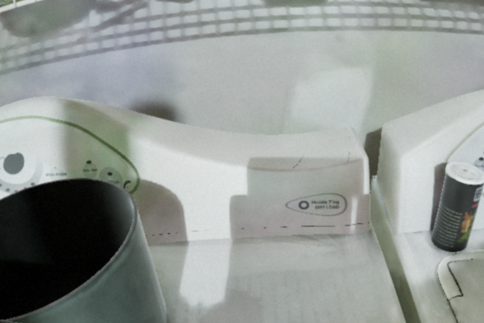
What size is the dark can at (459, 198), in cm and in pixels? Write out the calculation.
Real size: about 9.5 cm
Edge pixels: (446, 251), (468, 163)
Size in the image = sqrt((468 - 446)^2 + (251 - 163)^2) = 91 px
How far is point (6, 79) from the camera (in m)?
0.65
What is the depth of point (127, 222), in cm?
34.6
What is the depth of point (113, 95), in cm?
70.2
